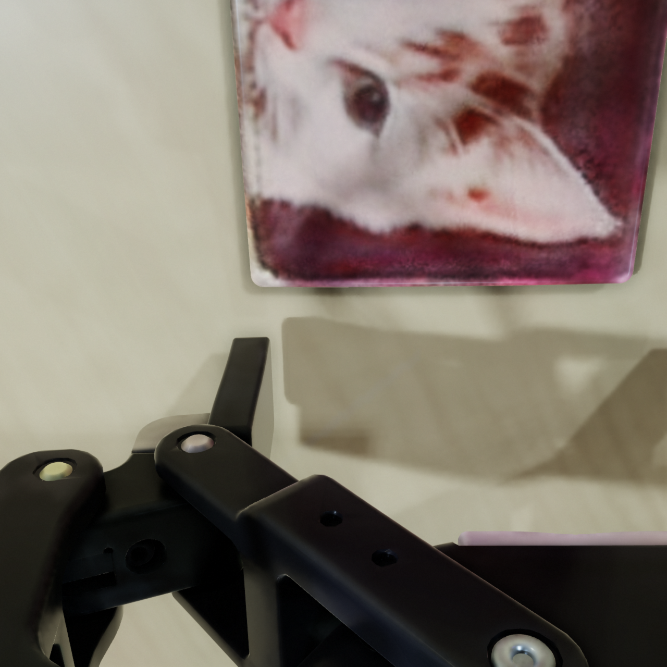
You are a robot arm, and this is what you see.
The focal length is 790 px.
Q1. Work out whether the spot at (276, 154) or the spot at (526, 340) is the more distant one. Reply in plain English.
A1. The farther one is the spot at (526, 340).

Q2. How far back from the lens is the spot at (295, 304)? No need to be exact. Reply in plain English.
A2. Looks like 0.17 m.

Q3. Check whether the distance from the camera to the spot at (188, 241) exceeds 0.1 m.
A3. Yes

Q4. Please tell me the depth of the spot at (275, 160) as seen from the camera. No need to be exact. Reply in plain English.
A4. Around 0.15 m.

Q5. How do the spot at (456, 424) and the spot at (249, 641) compare, which is closer to the camera? Reply in plain English.
A5. I'd say the spot at (249, 641).

Q6. how far between the spot at (249, 641) and the spot at (276, 154)
No need to be exact. Reply in plain English.
A6. I get 0.09 m.

Q7. Quick check: how far is the spot at (526, 340) from the spot at (295, 304)? No need to be exact. Reply in plain English.
A7. Approximately 0.05 m.

